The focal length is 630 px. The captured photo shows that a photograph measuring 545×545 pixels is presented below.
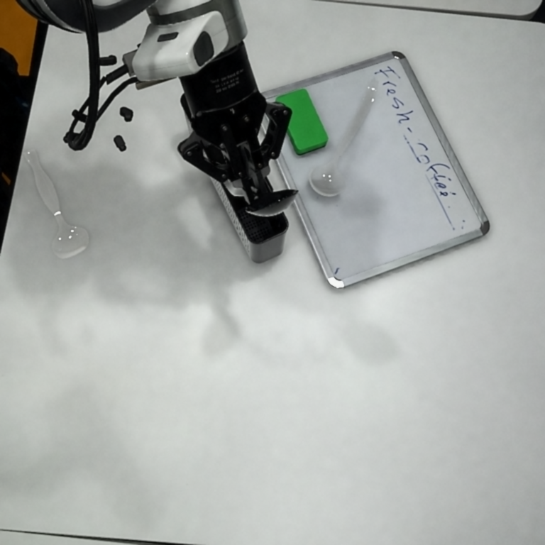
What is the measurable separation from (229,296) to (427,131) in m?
0.433

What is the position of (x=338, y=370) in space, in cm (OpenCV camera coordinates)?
(9.9, 14.7, 94.2)

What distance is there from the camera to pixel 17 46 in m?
1.902

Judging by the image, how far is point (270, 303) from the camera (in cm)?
96.5

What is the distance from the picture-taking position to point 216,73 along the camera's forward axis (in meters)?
0.605

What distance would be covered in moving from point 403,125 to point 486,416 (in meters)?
0.486

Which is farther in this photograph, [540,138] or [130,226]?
[540,138]

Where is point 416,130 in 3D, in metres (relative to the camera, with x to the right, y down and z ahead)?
(0.242, -0.238, 1.046)

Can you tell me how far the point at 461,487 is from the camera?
35.56 inches

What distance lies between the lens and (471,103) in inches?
42.47

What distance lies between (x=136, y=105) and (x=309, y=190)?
1.066 ft

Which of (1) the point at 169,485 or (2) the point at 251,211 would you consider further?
(1) the point at 169,485

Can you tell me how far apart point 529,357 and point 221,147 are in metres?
0.595

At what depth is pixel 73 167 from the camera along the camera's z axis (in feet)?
3.318

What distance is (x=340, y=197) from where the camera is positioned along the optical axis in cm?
100.6

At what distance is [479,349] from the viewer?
96.0cm

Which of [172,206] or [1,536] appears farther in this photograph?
[172,206]
